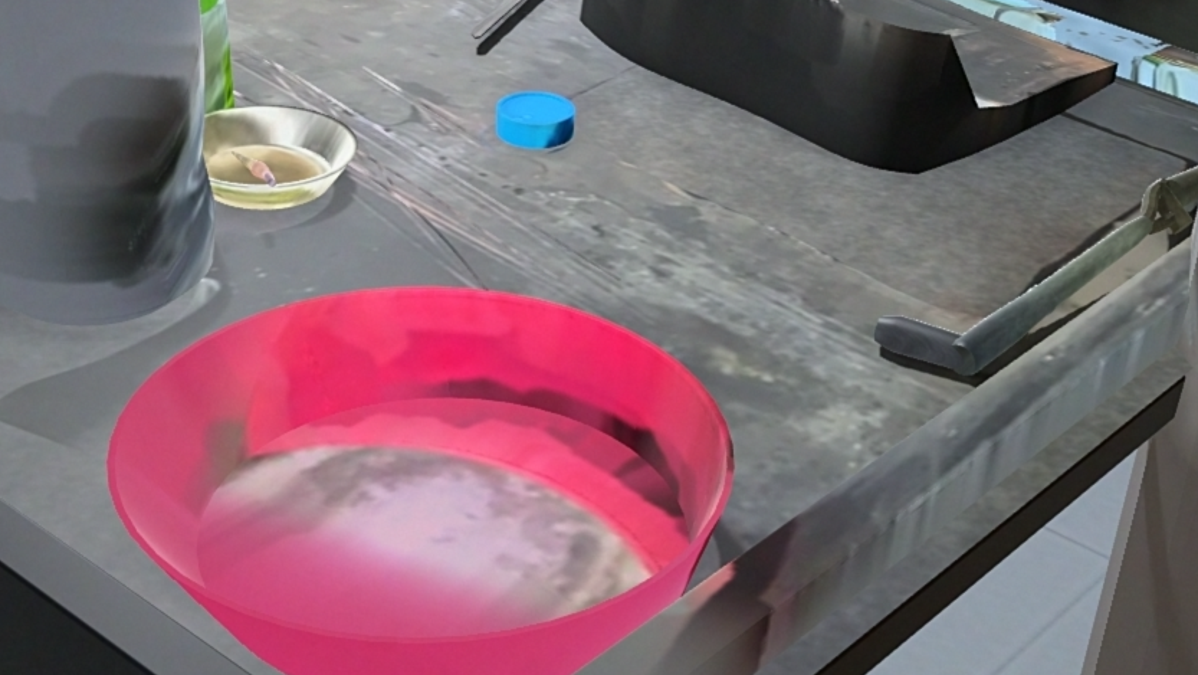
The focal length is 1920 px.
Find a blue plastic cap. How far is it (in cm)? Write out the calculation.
Pixel: (527, 112)
Opposite edges: (496, 120), (573, 120)
Span in pixels = 573 - 496 = 77 px
Real span ≈ 3.0 cm
Depth = focal length * real span / span in pixels = 1920 * 3.0 / 77 = 74.8 cm
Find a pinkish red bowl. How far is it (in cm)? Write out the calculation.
Pixel: (492, 458)
Opposite edges: (108, 457), (711, 532)
Span in pixels = sqrt((711 - 108)^2 + (532 - 457)^2) = 608 px
Real span ≈ 16.3 cm
Depth = focal length * real span / span in pixels = 1920 * 16.3 / 608 = 51.5 cm
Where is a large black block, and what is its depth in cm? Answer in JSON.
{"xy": [924, 91], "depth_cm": 73.6}
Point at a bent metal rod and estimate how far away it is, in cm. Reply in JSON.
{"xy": [1041, 298], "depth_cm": 65.0}
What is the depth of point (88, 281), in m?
0.598
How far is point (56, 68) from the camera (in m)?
0.556
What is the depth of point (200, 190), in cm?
61.8
